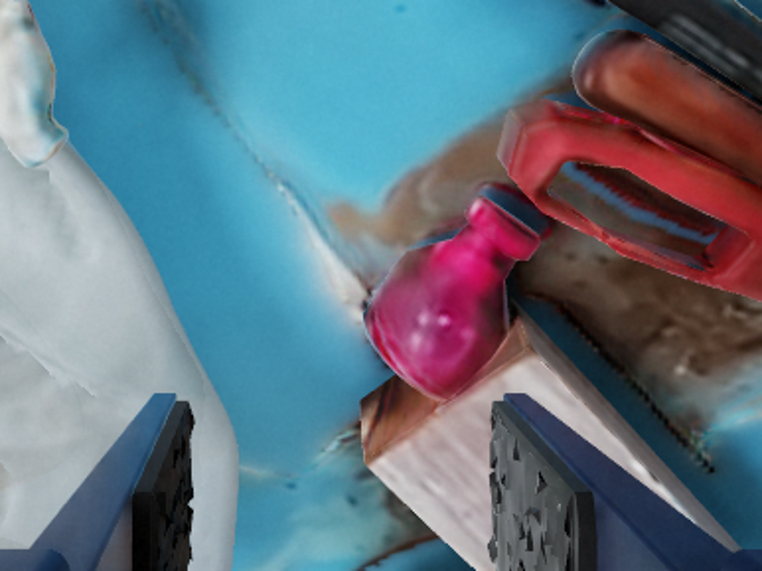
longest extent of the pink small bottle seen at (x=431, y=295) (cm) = 4.6
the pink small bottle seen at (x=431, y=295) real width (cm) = 3.0
